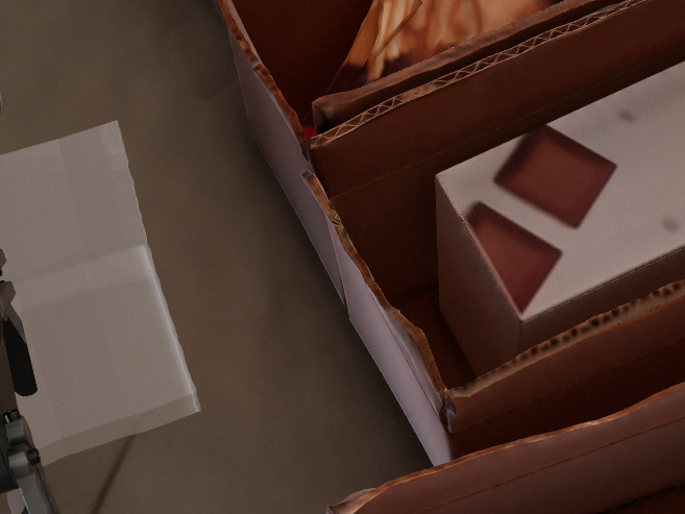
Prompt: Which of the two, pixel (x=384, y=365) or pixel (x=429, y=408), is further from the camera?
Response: pixel (x=384, y=365)

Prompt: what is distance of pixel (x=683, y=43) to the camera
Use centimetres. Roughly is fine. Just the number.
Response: 61

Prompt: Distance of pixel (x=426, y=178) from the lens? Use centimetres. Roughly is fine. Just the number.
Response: 62

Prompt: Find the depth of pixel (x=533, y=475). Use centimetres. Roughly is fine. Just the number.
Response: 56

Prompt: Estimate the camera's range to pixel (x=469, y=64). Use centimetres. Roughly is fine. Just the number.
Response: 56

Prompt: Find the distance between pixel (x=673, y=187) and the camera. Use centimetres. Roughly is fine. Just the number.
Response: 58

